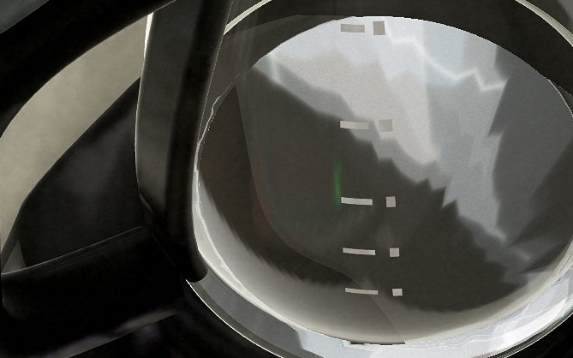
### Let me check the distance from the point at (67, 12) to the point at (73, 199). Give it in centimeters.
Straight line: 15.3 cm.

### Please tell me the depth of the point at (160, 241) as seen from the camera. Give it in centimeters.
I'd say 36.9 cm.

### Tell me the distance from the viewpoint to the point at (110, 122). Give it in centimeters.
Depth: 42.3 cm.

